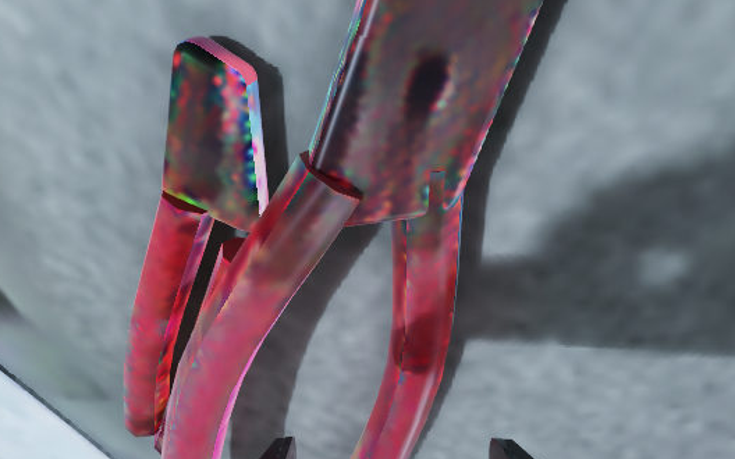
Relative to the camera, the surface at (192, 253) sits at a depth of 9 cm.
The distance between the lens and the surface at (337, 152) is 7 cm.
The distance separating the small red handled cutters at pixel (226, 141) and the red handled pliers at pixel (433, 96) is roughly 4 cm.
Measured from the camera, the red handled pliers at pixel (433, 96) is 6 cm away.
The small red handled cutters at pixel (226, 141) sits 8 cm from the camera.
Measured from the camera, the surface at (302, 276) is 8 cm away.
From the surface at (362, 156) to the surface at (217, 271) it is 4 cm.
